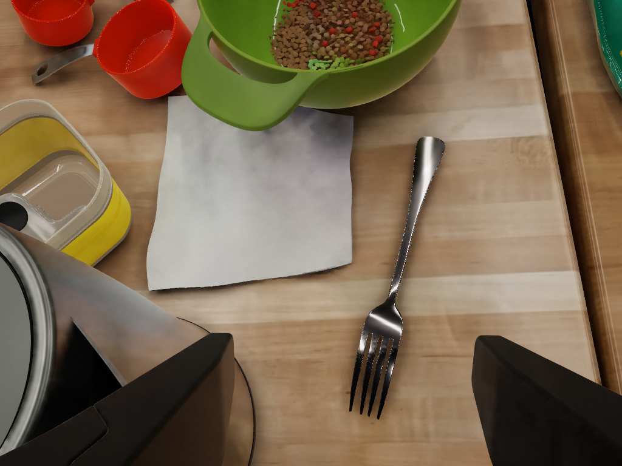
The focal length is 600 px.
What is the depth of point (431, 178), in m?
0.427
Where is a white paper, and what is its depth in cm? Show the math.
Position in the image: (260, 210)
Opposite edges: (157, 193), (351, 194)
Size in pixels = sqrt((351 - 157)**2 + (194 - 193)**2) = 194 px
True size ~ 14.5 cm
Distance = focal length * true size / size in pixels = 600 * 14.5 / 194 = 44.8 cm
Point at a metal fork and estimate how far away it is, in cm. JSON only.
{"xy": [393, 326], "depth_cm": 37.6}
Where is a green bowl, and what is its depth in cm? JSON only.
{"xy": [421, 37], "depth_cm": 37.2}
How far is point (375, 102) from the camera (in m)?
0.464
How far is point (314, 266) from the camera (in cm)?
41.1
